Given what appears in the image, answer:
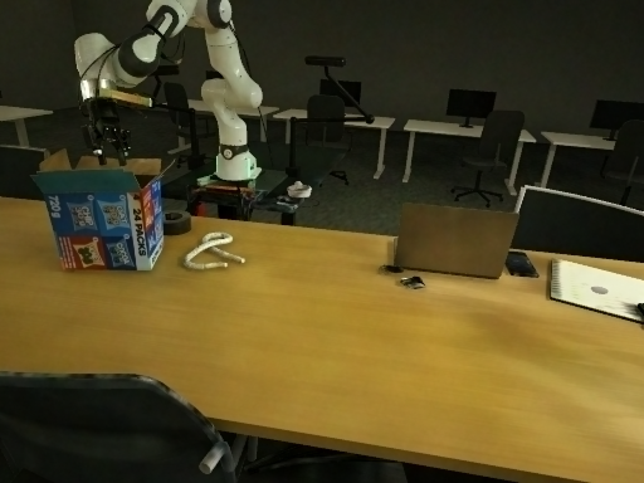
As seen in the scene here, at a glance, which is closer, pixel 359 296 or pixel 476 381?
pixel 476 381

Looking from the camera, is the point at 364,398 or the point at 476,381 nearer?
the point at 364,398

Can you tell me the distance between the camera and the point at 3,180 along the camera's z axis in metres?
1.909

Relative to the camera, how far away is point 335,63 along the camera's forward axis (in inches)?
59.99

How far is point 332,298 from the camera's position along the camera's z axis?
45.43 inches

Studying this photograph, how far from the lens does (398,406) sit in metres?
0.815

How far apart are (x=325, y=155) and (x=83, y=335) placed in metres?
1.765

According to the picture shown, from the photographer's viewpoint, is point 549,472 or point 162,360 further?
point 162,360

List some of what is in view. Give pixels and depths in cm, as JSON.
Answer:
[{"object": "open laptop", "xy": [481, 234], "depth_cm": 121.9}, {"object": "white rope", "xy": [210, 244], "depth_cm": 135.7}, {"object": "open snack box", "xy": [107, 227], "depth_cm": 117.5}]

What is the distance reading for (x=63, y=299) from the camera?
42.58 inches

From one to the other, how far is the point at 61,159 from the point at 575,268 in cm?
154.9

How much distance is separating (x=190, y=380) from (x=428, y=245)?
0.742m

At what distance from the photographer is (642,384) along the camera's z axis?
2.982ft

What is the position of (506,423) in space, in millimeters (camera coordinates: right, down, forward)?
(333, 328, 793)

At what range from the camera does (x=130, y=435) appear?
737mm

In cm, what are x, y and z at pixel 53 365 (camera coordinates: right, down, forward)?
(-53.1, 24.5, 86.8)

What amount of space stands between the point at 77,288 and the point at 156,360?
395 millimetres

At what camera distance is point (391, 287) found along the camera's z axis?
1226 mm
